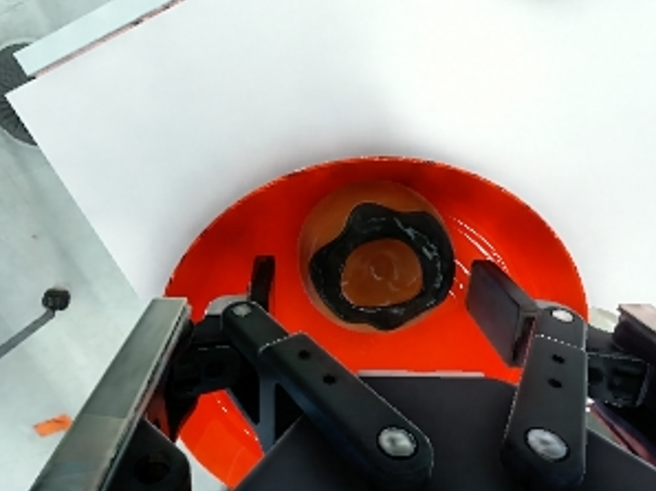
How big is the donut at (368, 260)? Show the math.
Physical span ≈ 5.8 cm
Edges: (297, 256), (455, 256)
Span in the image = 455 - 297 = 158 px
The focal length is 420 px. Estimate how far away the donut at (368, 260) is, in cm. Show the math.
Depth = focal length · physical span / span in the image = 420 · 5.8 / 158 = 15.4 cm
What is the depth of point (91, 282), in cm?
109.9
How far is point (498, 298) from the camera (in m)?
0.14
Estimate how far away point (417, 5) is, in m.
0.15
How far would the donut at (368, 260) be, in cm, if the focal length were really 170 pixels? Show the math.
Depth = focal length · physical span / span in the image = 170 · 5.8 / 158 = 6.2 cm
